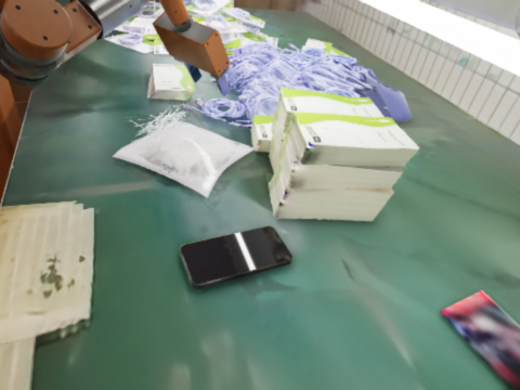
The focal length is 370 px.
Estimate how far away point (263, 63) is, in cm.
106.5
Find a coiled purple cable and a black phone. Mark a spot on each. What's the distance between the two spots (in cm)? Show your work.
Coiled purple cable: pixel (229, 103), depth ~ 90.4 cm
Black phone: pixel (264, 246), depth ~ 56.0 cm
Offset across the image ~ 31.6 cm
Depth offset = 90.4 - 56.0 = 34.4 cm
Total distance = sqrt(offset across the image**2 + depth offset**2) = sqrt(31.6**2 + 34.4**2) = 46.7 cm
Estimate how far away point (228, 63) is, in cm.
78.6
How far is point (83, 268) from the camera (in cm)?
49.7
